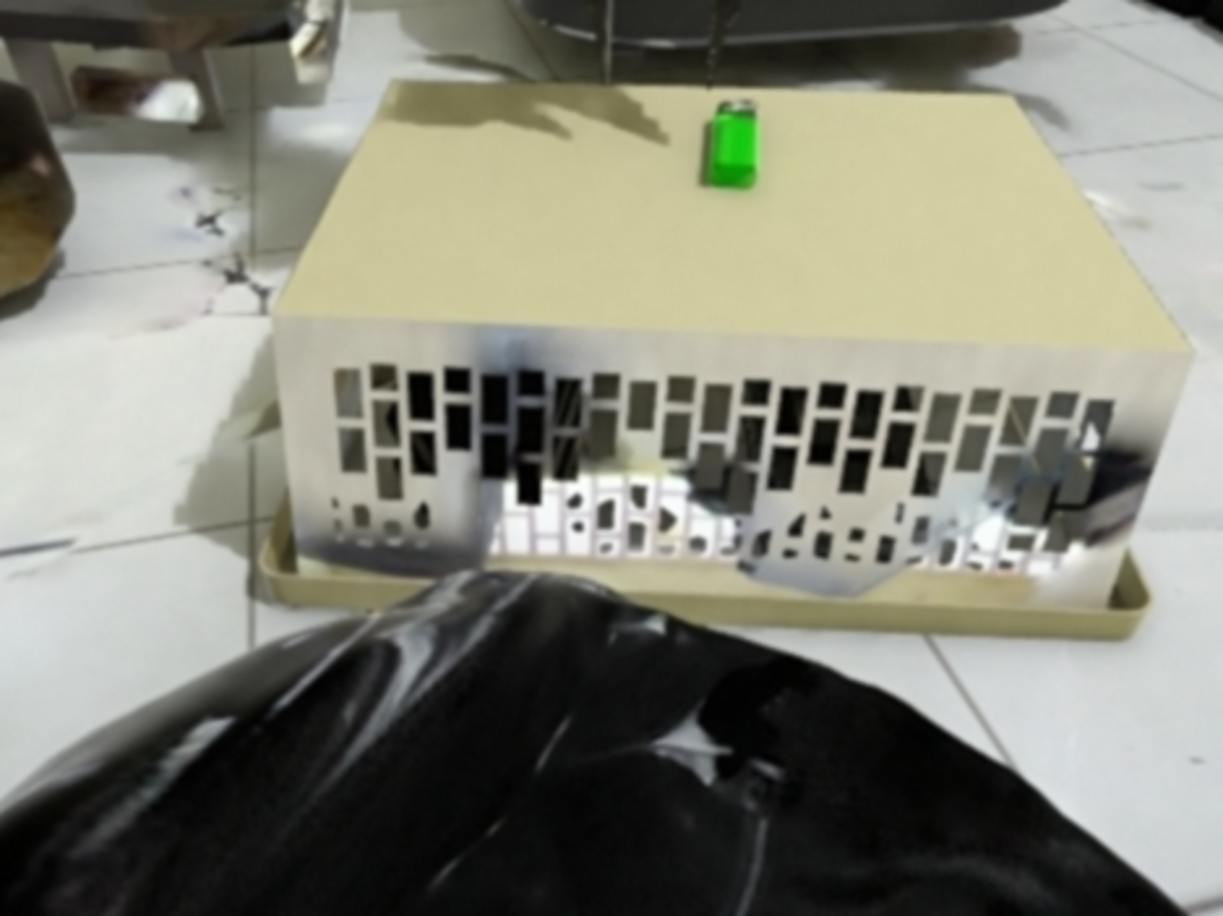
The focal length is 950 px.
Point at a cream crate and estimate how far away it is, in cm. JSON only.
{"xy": [598, 277], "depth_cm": 39.4}
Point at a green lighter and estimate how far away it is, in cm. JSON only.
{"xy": [736, 168], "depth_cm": 44.9}
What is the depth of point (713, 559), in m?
0.436
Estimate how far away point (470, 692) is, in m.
0.235
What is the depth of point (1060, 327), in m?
0.370
